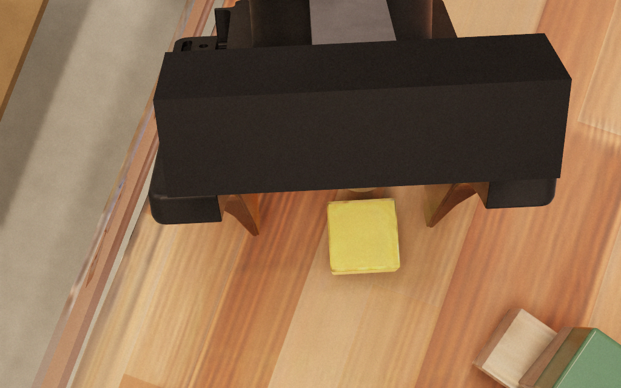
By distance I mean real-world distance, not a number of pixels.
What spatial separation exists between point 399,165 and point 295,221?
0.206 metres

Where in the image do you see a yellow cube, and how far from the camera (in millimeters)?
[372,251], 382 millimeters

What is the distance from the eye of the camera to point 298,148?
0.208 m

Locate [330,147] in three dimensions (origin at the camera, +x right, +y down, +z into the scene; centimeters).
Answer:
(0.4, -1.0, 20.8)

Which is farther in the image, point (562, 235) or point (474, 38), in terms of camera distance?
point (562, 235)

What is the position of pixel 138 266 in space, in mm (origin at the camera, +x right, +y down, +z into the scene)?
(-76, 32, 415)

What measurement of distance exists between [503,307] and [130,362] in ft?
0.538

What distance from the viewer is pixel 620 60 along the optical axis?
417 mm

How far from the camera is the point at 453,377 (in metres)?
0.403

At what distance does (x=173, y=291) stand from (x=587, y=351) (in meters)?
0.182

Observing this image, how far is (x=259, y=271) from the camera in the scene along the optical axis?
41.2cm

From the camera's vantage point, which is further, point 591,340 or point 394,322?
point 394,322

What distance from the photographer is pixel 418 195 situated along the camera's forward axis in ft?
1.357

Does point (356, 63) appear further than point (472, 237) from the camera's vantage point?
No

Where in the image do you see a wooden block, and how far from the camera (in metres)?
(511, 339), 0.375 metres

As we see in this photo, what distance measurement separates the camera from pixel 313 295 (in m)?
0.410

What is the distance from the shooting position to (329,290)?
0.410m

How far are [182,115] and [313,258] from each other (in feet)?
0.708

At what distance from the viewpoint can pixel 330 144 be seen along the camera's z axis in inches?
8.19
